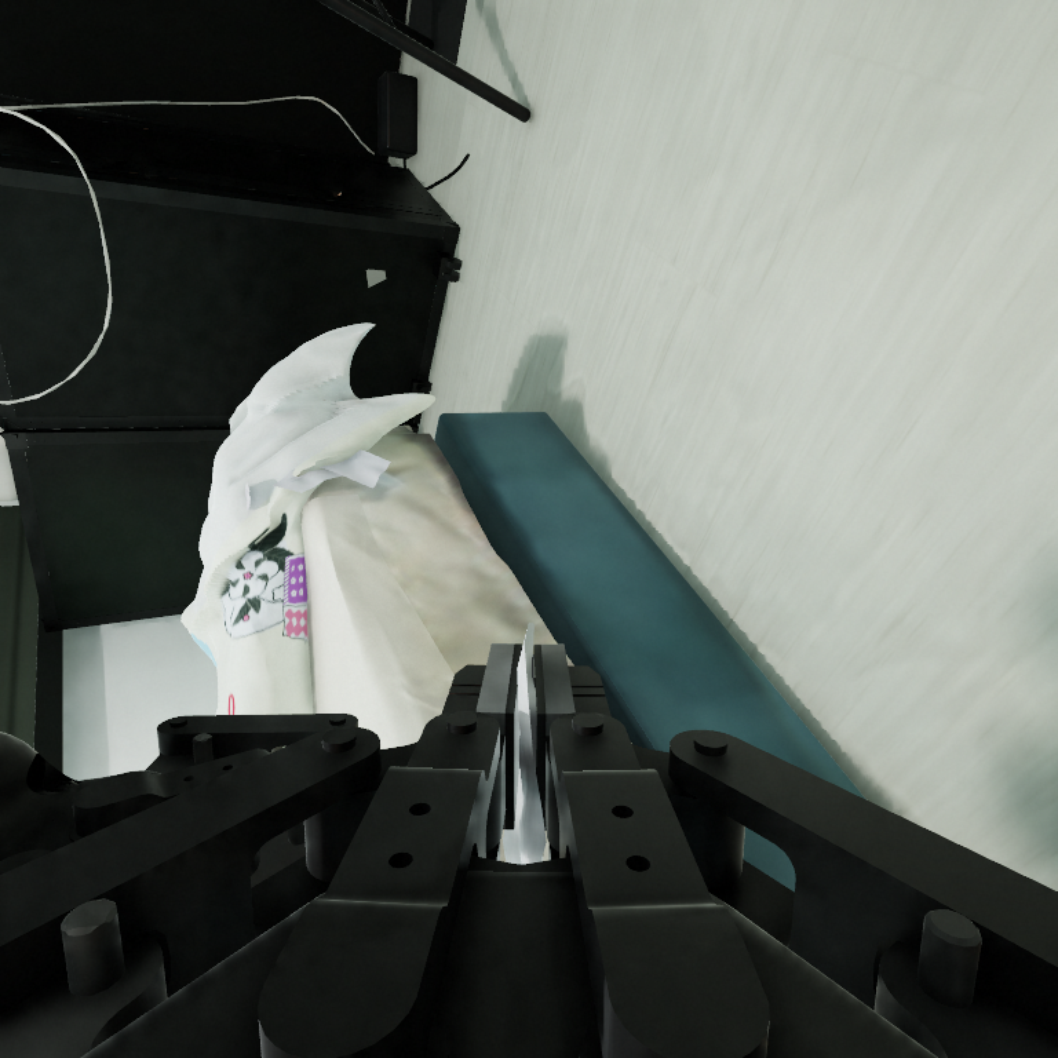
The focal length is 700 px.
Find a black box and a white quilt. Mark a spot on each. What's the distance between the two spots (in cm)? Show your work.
Black box: pixel (400, 99), depth ≈ 156.5 cm
White quilt: pixel (281, 430), depth ≈ 86.9 cm
Difference across the image ≈ 83.9 cm
Depth difference = 156.5 − 86.9 = 69.6 cm
Distance = √(difference across the image² + depth difference²) = √(83.9² + 69.6²) = 109.0 cm
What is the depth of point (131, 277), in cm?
124.8
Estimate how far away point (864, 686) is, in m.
0.71
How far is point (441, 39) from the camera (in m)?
1.45
